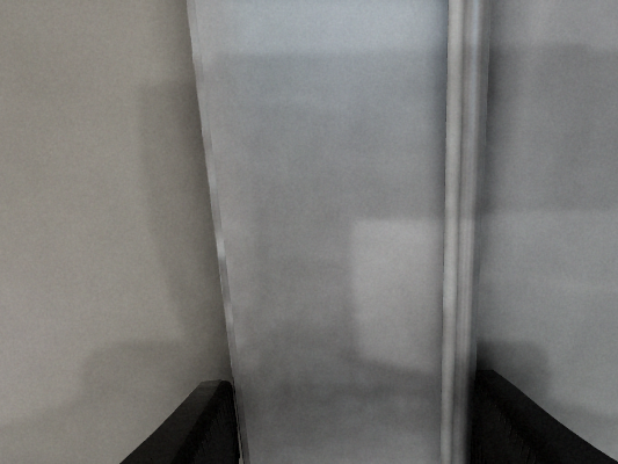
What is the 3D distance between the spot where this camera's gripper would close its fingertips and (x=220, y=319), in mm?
37

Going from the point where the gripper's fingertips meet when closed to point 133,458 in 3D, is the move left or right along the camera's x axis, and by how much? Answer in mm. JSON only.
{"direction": "left", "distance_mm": 39}

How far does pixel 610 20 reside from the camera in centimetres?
9.2

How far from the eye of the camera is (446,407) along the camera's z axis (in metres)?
0.109

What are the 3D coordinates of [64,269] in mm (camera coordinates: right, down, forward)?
(-56, 9, 121)

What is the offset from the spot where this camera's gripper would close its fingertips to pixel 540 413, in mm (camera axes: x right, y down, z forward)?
(31, -8, -27)

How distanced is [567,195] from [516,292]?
0.073 feet

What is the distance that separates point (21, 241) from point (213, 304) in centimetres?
4.5

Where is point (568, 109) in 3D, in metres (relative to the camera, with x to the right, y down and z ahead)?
(0.048, -0.023, 0.097)

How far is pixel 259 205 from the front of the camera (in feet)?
0.324

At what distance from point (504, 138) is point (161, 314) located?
85 mm

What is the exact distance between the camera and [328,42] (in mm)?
91

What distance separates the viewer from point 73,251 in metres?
0.119

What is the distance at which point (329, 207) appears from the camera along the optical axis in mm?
100

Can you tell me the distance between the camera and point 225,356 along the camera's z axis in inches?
5.01

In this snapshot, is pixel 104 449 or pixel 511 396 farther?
pixel 104 449

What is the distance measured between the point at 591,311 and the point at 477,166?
0.143 feet

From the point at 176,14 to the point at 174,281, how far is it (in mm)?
57

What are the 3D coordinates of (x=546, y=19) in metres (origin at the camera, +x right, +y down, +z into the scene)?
(0.042, -0.038, 0.092)

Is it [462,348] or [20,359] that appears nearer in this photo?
[462,348]

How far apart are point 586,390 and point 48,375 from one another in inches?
4.96

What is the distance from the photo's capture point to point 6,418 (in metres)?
0.134

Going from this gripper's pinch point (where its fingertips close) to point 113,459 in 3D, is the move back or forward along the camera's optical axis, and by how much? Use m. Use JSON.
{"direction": "forward", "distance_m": 0.019}

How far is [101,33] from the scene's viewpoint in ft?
0.343
